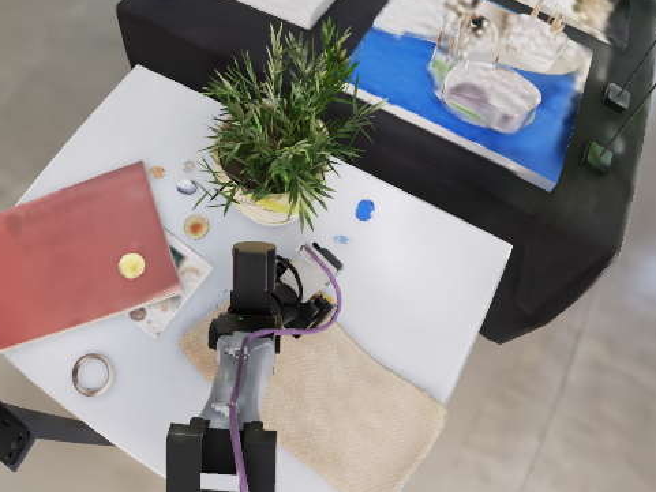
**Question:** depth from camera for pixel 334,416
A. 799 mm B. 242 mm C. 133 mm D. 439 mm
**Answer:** A.

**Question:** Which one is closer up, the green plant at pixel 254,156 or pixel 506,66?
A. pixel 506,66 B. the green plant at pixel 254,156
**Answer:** B.

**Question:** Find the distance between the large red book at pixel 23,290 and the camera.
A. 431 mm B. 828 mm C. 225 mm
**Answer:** B.

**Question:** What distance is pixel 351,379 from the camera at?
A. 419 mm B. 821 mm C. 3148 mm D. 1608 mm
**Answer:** B.

